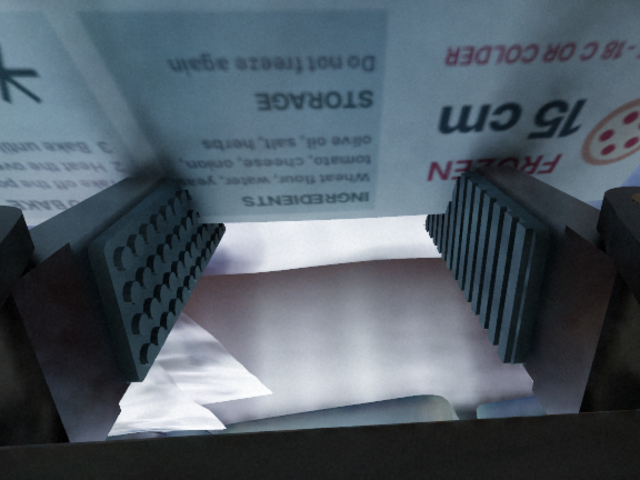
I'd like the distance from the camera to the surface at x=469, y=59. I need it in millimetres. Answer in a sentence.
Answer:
Seen from the camera, the surface at x=469, y=59 lies at a depth of 60 mm.
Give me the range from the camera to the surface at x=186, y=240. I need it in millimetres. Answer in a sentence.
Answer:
From where the picture was taken, the surface at x=186, y=240 is about 84 mm away.
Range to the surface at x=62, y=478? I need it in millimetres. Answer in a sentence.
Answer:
The surface at x=62, y=478 appears at a camera distance of 23 mm.
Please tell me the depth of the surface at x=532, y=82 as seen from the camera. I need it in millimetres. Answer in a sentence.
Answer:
Seen from the camera, the surface at x=532, y=82 lies at a depth of 63 mm.
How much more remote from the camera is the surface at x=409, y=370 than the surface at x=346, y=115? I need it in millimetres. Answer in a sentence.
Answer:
The surface at x=409, y=370 is farther from the camera than the surface at x=346, y=115 by 190 mm.
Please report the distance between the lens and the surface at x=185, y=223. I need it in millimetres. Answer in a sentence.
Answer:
The surface at x=185, y=223 has a depth from the camera of 81 mm.
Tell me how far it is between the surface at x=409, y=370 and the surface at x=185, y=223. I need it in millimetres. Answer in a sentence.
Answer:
The 3D distance between the surface at x=409, y=370 and the surface at x=185, y=223 comes to 211 mm.
